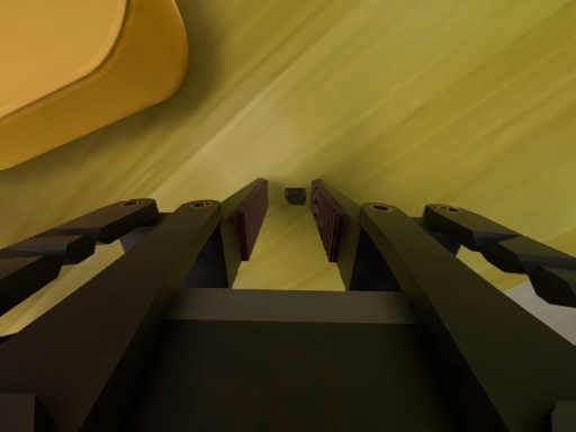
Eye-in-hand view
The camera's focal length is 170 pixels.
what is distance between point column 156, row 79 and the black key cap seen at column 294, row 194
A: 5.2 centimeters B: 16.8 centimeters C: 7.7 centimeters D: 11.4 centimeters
D
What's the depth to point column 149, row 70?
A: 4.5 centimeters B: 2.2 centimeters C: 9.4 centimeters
C
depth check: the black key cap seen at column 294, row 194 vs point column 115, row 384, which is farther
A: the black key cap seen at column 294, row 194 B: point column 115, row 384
A
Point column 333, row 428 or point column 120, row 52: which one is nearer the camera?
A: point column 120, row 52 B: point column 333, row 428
B
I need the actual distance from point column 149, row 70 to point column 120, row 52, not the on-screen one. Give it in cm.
1.9 centimeters
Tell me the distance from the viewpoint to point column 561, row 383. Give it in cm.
1.2 centimeters
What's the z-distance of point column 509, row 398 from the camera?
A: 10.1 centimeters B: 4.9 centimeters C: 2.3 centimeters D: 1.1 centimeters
D
